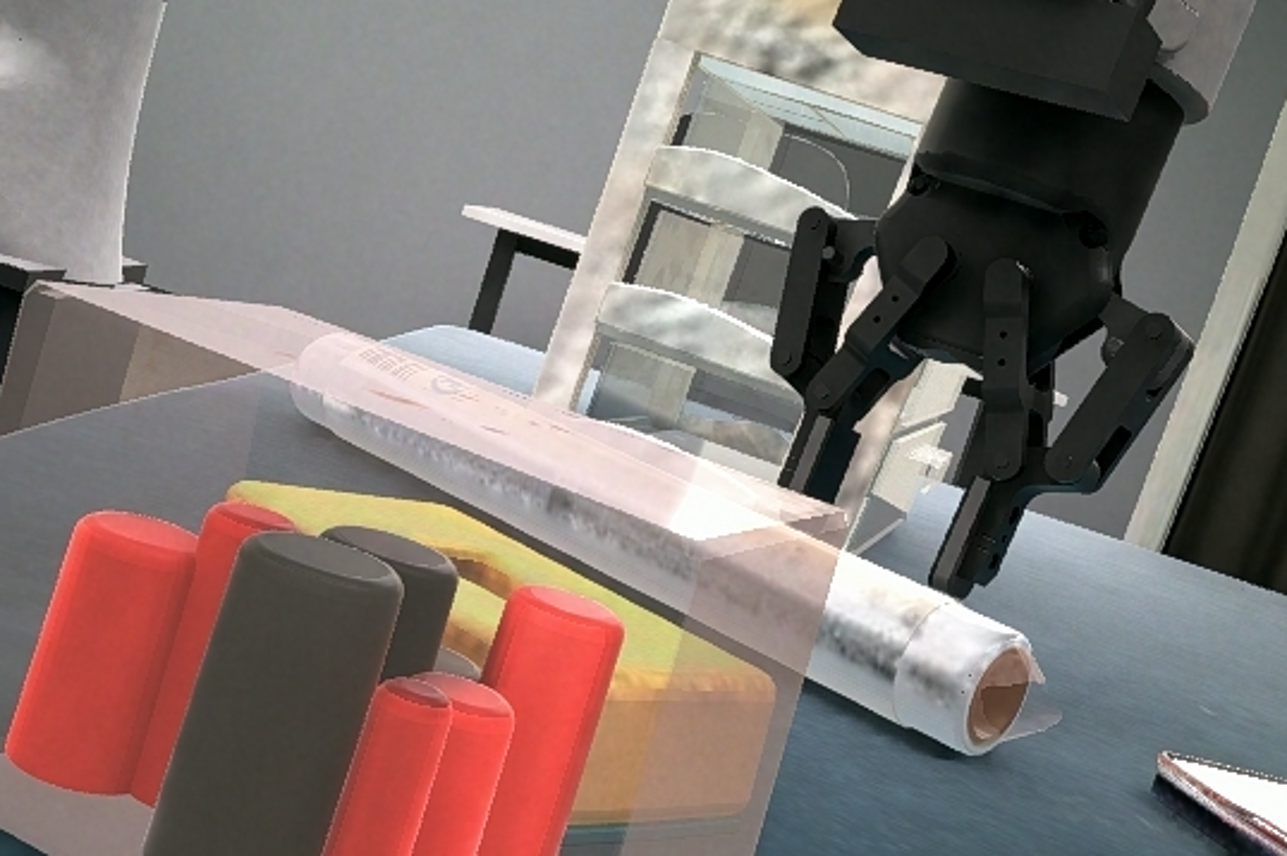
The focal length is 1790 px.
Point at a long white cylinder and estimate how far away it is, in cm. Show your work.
Location: (972, 675)
Opposite edges: (909, 726), (963, 606)
Span in pixels = √((963 − 909)² + (726 − 606)²) = 132 px
True span ≈ 3.6 cm
Distance from the camera = focal length × true span / span in pixels = 1790 × 3.6 / 132 = 48.8 cm
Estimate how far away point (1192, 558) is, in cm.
125.9
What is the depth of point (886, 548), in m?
0.838
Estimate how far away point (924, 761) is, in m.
0.469
